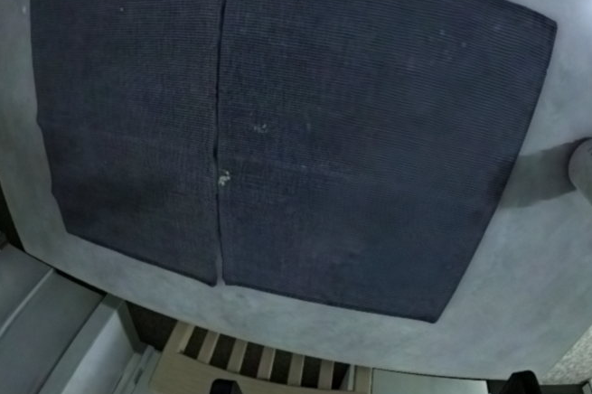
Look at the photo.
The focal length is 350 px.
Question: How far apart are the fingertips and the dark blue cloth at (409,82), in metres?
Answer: 0.278m.

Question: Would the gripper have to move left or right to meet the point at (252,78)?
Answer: Left.

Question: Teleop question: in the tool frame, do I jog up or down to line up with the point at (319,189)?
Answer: Down.

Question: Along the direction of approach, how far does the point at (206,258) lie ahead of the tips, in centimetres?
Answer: 30.1cm.

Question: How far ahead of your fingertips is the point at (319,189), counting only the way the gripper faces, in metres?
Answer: 0.282m.

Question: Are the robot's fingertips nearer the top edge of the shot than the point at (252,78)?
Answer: No.

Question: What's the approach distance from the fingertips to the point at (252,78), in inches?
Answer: 11.3in.

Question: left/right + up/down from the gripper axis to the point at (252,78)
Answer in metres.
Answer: Left 0.105m; up 0.042m.

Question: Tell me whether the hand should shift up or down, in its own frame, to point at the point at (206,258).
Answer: Down.

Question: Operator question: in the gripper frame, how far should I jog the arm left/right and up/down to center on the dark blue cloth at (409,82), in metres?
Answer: Right 0.054m; up 0.039m.

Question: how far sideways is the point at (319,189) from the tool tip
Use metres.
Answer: Left 0.038m.

